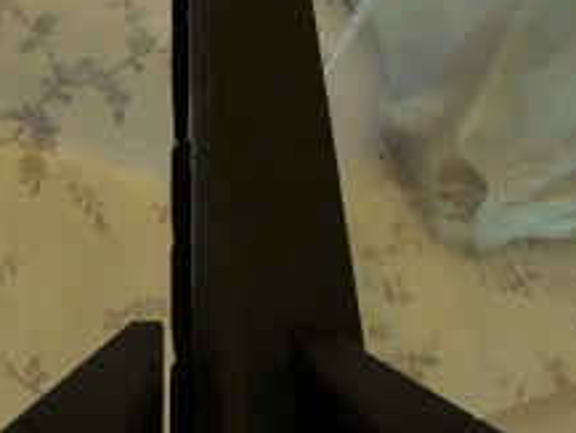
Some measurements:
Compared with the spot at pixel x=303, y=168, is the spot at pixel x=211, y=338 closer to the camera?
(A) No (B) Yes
B
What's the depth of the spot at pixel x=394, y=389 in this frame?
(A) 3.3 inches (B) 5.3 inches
A
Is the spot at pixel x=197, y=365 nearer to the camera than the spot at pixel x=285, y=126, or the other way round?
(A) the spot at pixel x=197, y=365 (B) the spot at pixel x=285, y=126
A
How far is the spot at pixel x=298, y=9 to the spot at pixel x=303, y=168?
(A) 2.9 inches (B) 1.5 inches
B
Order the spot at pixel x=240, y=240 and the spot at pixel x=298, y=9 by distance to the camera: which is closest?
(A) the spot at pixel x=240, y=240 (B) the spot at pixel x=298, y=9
A
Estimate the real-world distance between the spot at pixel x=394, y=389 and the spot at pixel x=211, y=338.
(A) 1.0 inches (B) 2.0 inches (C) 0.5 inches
A
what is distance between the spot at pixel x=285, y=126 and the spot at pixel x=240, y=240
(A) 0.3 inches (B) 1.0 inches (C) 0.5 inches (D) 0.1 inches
B
